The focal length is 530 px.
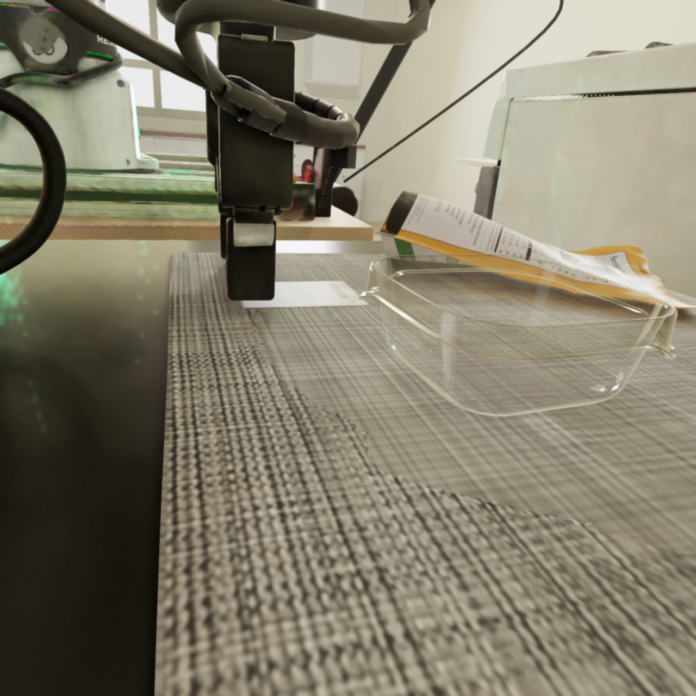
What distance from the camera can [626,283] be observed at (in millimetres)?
319

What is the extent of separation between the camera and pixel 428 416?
0.16 meters

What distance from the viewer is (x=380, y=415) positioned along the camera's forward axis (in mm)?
163

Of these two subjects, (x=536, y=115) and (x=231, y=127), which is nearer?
(x=231, y=127)

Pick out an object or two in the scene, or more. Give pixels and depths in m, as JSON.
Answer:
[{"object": "black mug", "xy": [48, 145], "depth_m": 0.203}, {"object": "clear container", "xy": [495, 346], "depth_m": 0.139}]

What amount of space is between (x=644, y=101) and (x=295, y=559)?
22.14 inches

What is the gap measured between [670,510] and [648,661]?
0.162ft

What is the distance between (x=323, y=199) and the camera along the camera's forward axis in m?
0.24

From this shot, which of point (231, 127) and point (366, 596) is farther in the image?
point (231, 127)

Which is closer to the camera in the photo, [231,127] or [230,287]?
[231,127]

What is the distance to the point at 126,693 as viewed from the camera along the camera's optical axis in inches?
3.20

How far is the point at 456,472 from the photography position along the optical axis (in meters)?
0.14

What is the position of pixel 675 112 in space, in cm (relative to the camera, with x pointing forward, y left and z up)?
(47.3, -29.1, 20.9)

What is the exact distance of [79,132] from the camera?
0.52 metres

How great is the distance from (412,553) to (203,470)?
55 millimetres

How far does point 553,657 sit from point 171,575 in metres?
0.07

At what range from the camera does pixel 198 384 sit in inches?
6.84

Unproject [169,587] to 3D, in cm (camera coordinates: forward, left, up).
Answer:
(9.7, 3.3, -4.4)
